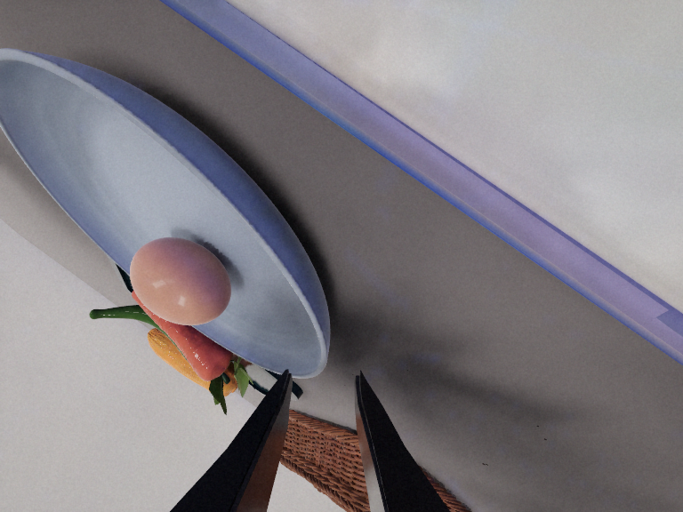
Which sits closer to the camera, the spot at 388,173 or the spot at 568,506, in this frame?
From the camera's viewpoint, the closer of the spot at 388,173 and the spot at 568,506 is the spot at 388,173.

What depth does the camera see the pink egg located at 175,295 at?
Seen from the camera, the pink egg located at 175,295 lies at a depth of 138 mm.

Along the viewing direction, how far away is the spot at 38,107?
The camera is separated from the spot at 38,107 by 128 mm.

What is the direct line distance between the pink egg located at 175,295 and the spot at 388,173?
In the real scene, the pink egg located at 175,295 and the spot at 388,173 are separated by 119 mm, point to point.

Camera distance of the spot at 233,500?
The spot at 233,500 is at a depth of 69 mm.

